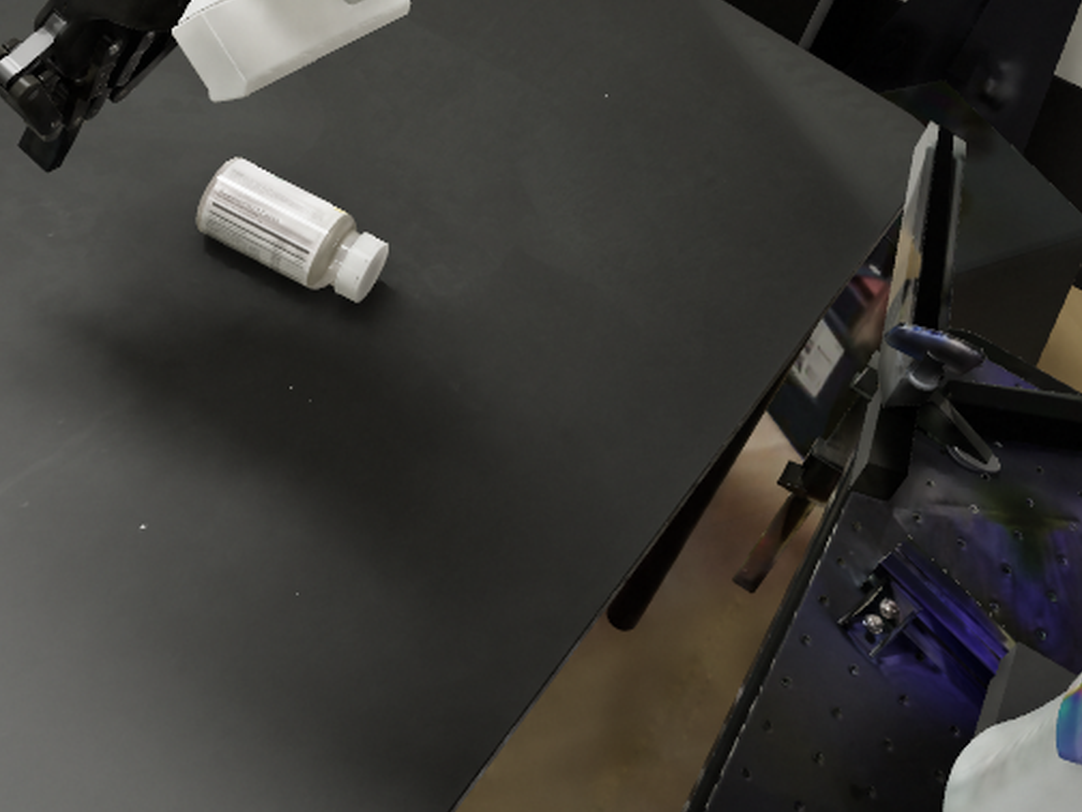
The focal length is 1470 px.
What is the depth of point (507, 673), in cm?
75.1
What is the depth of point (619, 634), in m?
1.64
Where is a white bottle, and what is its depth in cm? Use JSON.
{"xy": [299, 254], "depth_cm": 86.2}
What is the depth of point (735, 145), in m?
1.11
